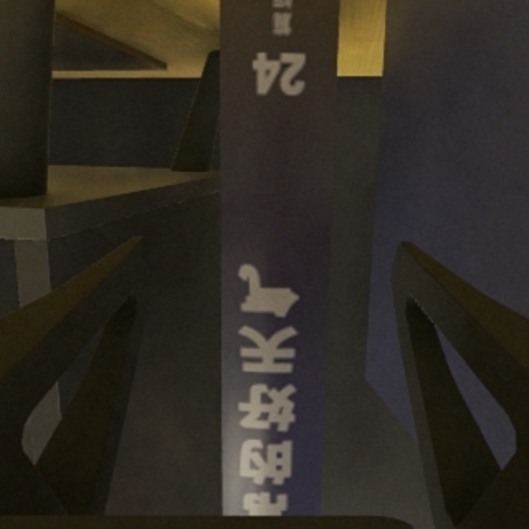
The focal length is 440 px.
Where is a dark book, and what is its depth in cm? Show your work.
Location: (286, 265)
Opposite edges: (220, 173), (333, 173)
Size in the image = 333 - 220 = 113 px
True size ~ 3.5 cm
Distance from the camera = focal length * true size / size in the image = 440 * 3.5 / 113 = 13.6 cm
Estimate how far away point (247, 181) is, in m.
0.138
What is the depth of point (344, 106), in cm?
59.6
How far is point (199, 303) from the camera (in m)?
0.364
